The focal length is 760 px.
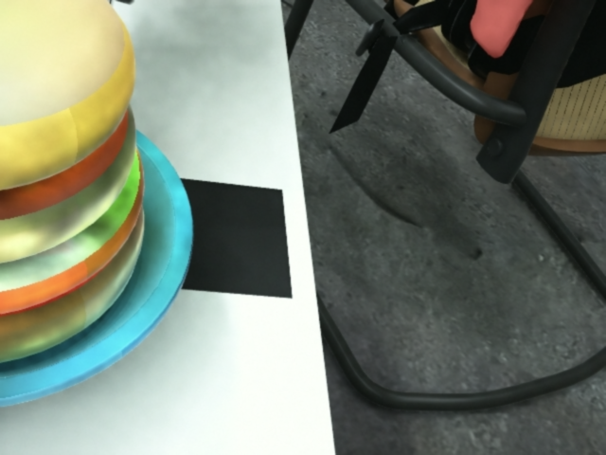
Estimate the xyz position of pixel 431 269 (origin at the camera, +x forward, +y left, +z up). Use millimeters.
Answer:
(1401, -236, -77)

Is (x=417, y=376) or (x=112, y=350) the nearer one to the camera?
(x=112, y=350)

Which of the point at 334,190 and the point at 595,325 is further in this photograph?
the point at 334,190

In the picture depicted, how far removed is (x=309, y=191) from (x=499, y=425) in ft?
1.842

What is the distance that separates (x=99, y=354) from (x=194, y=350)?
0.156ft

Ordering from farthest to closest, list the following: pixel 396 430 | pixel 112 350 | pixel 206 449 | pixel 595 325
pixel 595 325 → pixel 396 430 → pixel 206 449 → pixel 112 350

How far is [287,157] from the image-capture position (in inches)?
10.50

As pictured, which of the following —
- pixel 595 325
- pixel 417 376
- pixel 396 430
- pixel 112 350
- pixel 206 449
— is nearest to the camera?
pixel 112 350

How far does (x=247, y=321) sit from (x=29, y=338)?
7.0cm

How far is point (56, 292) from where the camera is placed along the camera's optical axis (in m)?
0.148

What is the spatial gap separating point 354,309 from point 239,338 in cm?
109.4

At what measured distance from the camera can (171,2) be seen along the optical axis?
325 mm

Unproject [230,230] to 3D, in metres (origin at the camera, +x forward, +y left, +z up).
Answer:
(0.235, 0.022, -0.001)

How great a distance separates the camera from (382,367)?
1.215 metres

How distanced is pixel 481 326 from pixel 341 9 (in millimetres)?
1067

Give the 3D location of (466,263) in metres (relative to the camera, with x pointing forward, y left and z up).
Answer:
(1.433, -0.307, -0.069)

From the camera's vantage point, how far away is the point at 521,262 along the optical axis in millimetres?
1472

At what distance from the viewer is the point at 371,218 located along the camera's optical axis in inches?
57.71

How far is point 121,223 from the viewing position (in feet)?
0.521

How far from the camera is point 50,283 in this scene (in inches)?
5.74

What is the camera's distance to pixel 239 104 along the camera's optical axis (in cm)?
28.3

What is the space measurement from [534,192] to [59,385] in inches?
60.75

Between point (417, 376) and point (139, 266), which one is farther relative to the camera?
point (417, 376)
